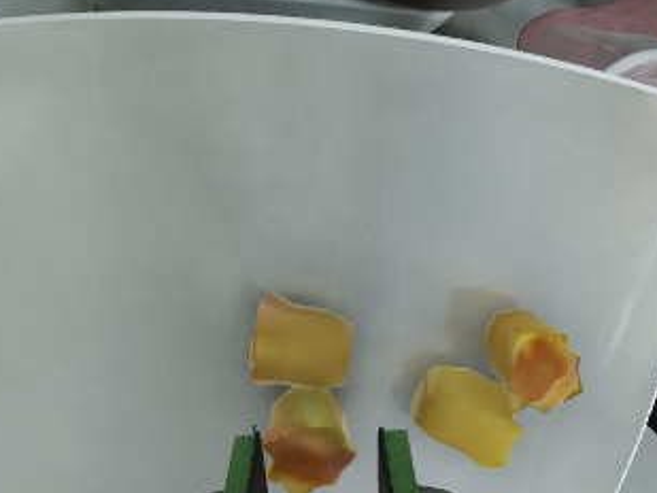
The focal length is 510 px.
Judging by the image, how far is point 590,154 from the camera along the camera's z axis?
17.4 centimetres

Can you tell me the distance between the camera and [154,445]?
193 mm

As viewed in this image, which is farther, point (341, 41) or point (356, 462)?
point (356, 462)

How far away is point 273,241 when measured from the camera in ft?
0.579

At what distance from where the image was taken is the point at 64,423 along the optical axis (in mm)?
190

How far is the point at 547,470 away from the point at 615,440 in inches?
1.45

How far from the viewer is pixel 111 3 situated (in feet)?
2.326

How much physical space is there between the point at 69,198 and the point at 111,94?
41 mm

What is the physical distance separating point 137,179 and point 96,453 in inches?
4.74

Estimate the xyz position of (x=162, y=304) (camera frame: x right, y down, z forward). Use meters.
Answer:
(-0.061, 0.021, 0.180)

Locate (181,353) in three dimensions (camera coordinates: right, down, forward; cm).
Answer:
(-5.5, 4.0, 18.4)

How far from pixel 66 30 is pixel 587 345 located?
0.773ft

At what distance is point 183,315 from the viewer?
0.181m

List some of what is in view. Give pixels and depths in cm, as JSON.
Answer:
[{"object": "white round container", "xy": [615, 69], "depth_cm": 37.9}, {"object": "dumpling", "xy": [326, 451], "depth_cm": 15.3}]

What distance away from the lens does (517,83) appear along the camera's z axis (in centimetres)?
16.8

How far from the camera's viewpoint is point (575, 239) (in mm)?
181
